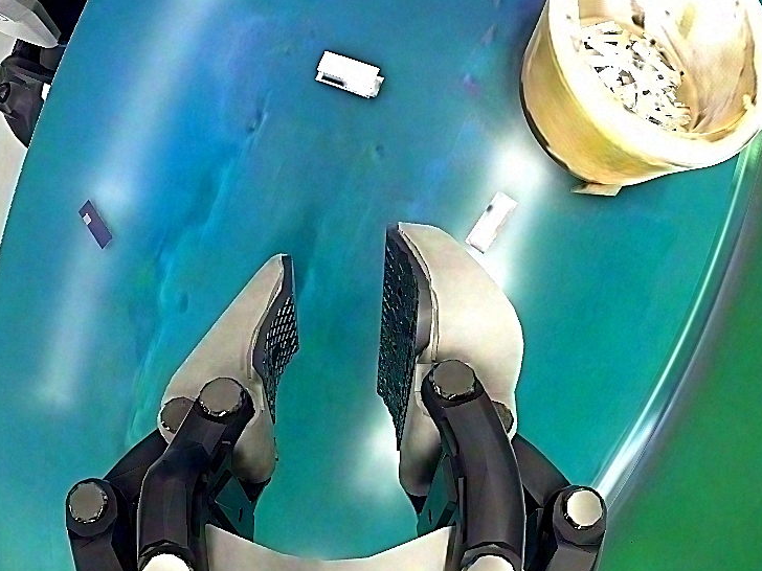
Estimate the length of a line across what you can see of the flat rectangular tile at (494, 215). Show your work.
True size: about 3.3 cm
Edges: (474, 247), (508, 196)
Size in pixels = sqrt((508 - 474)^2 + (247 - 196)^2) = 61 px
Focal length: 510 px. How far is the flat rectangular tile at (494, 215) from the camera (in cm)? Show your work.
Distance from the camera = focal length * true size / size in pixels = 510 * 3.3 / 61 = 27.6 cm
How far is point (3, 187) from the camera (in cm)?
126.1
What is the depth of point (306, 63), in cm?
28.1
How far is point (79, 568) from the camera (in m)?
0.065
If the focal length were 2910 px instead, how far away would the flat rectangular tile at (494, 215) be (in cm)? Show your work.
Distance from the camera = focal length * true size / size in pixels = 2910 * 3.3 / 61 = 157.4 cm
